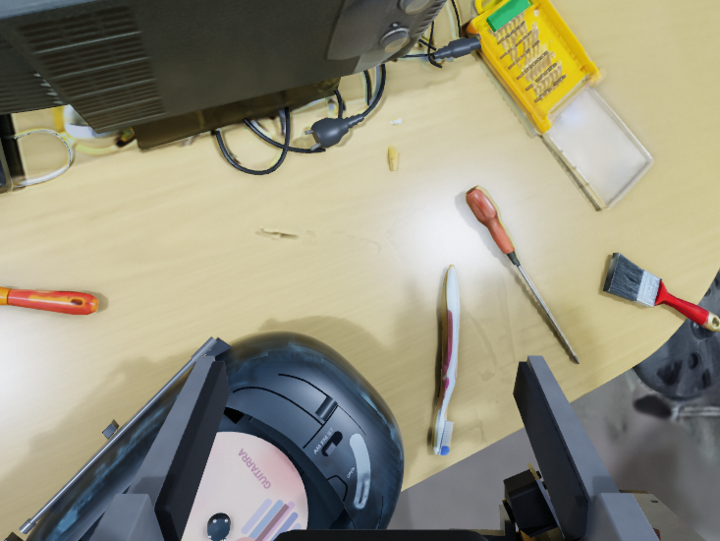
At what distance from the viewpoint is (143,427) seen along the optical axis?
32.4cm

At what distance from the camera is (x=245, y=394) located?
1.076ft

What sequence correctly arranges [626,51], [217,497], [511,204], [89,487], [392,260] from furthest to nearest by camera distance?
[626,51]
[511,204]
[392,260]
[217,497]
[89,487]

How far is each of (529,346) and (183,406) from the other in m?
0.48

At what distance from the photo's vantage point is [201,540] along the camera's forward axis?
0.33 metres

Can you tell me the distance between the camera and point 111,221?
1.425 ft

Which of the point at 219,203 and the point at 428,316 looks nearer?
the point at 219,203

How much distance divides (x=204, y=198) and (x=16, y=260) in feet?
0.52

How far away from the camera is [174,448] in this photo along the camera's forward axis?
0.366 feet

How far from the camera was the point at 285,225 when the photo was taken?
478 mm

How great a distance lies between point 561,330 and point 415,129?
274 millimetres

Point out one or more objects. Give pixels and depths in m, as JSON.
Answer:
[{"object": "black power cord", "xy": [217, 134], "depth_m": 0.461}, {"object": "long screwdriver", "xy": [505, 242], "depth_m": 0.525}, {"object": "red paint brush", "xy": [643, 281], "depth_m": 0.584}, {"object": "yellow bit case", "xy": [595, 140], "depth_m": 0.590}, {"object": "orange bit screwdriver", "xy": [52, 303], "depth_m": 0.401}]

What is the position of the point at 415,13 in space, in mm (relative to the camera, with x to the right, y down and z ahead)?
(40, -185, 356)

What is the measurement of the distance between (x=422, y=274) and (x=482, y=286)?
2.80 inches

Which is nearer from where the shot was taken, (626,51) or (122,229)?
(122,229)

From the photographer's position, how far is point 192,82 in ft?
1.13

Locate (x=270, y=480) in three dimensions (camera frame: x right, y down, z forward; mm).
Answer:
(-62, 145, 345)

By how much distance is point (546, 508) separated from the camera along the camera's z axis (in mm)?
248
